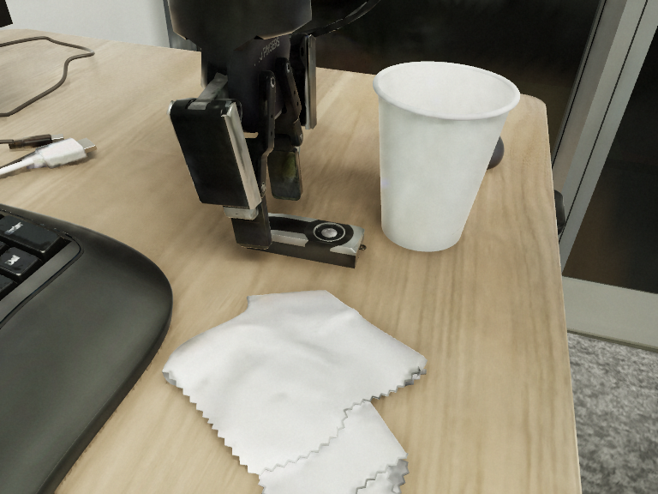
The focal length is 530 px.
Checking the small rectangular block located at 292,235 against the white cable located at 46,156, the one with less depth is the small rectangular block.
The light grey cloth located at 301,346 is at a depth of 286 mm.
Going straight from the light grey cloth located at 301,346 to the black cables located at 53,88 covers 450 mm.
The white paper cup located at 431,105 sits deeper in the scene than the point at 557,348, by 72 mm.
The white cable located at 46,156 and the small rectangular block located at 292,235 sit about 234 mm from each other.
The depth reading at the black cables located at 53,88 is 564 mm.
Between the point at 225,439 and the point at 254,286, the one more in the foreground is the point at 225,439.
